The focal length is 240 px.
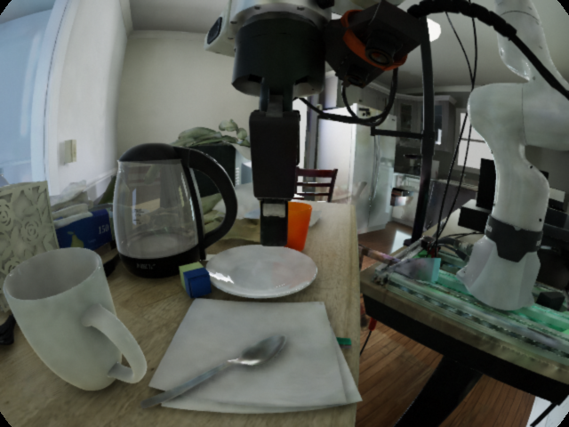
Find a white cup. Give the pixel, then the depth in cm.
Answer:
(62, 312), 9.4 cm

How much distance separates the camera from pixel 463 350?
11.75 inches

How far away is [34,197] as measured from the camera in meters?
0.225

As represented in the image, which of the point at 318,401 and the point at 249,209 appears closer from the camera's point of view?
the point at 318,401

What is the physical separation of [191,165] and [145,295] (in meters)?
0.205

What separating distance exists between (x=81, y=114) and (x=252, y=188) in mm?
1347

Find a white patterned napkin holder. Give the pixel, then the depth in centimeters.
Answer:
(26, 211), 20.7 centimeters

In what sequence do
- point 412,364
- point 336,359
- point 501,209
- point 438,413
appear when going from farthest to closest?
point 412,364 > point 438,413 > point 501,209 > point 336,359

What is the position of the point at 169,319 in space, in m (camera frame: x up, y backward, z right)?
(-0.126, -0.242, -0.137)

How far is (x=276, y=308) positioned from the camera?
277 mm

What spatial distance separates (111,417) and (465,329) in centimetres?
49.8

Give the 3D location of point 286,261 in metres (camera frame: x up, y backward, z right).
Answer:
(-0.081, -0.404, 0.004)

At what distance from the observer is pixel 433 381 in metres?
0.399

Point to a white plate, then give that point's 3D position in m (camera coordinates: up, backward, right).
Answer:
(272, 277), at (-0.096, -0.354, -0.018)

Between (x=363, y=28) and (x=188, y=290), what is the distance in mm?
342

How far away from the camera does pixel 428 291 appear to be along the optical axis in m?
0.372

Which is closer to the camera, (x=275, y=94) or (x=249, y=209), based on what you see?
(x=275, y=94)

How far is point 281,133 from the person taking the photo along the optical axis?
0.125m

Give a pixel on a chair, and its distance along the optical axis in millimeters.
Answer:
[317, 173], 2123 millimeters

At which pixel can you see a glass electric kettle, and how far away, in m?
[171, 238], 0.320 m

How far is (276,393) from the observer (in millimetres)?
158

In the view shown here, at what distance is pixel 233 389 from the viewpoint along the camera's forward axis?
0.523 feet
